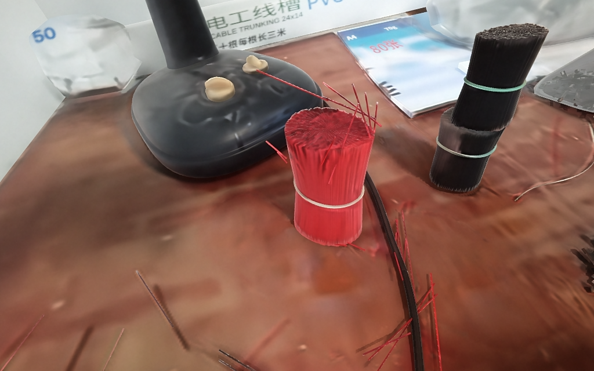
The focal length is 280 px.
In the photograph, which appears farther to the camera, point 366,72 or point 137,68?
point 137,68

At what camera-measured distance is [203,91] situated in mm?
301

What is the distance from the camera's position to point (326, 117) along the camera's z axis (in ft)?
0.577

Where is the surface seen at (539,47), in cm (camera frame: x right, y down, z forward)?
(13.9, -7.9, 16.3)

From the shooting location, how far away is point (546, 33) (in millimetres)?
159

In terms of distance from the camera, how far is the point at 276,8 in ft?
1.623

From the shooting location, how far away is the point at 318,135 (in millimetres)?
162

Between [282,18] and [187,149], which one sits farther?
[282,18]

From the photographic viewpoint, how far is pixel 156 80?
1.170 feet

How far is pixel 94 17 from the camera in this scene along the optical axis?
1.466 ft

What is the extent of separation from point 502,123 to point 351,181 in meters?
0.116

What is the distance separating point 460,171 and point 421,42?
0.323m

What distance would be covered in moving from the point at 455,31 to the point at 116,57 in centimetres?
52.6

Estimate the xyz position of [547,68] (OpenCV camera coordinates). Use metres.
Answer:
(0.302, -0.140, 0.340)

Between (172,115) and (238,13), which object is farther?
(238,13)

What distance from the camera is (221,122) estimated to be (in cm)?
27.6

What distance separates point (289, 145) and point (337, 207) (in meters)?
0.052

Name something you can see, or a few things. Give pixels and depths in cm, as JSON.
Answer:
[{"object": "black power cord", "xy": [416, 355], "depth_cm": 15.6}]
